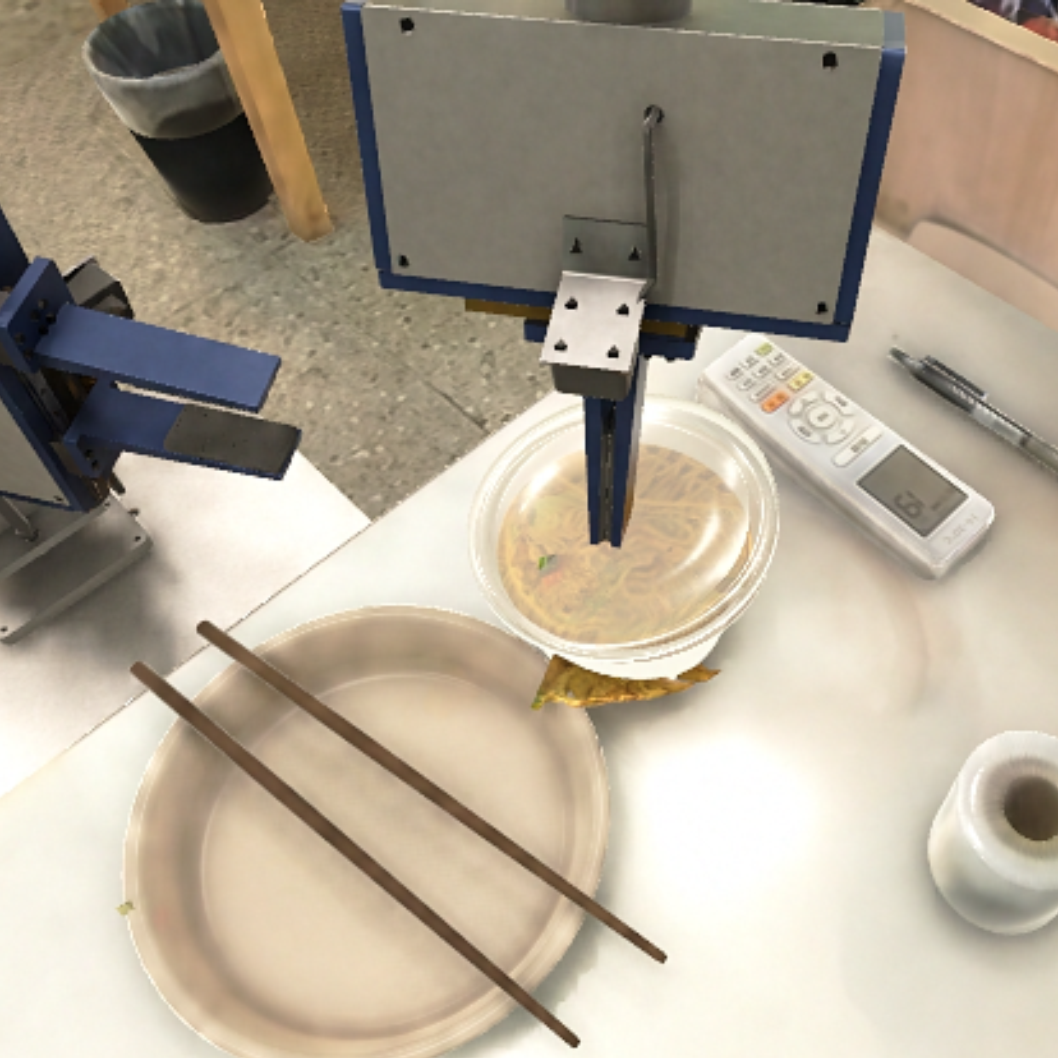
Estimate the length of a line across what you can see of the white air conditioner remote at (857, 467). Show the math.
True size ~ 15.9 cm
Endpoints: (715, 361), (968, 550)
Size in the image = sqrt((968 - 715)**2 + (550 - 361)**2) = 316 px
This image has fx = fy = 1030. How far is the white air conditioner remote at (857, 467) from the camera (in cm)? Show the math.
Distance = focal length * true size / size in the image = 1030 * 15.9 / 316 = 51.8 cm
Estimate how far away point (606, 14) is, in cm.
27.7
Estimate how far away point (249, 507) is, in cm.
107.5
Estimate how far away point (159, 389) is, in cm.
40.1
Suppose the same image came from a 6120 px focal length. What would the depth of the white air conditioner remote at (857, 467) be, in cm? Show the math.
Distance = focal length * true size / size in the image = 6120 * 15.9 / 316 = 307.9 cm
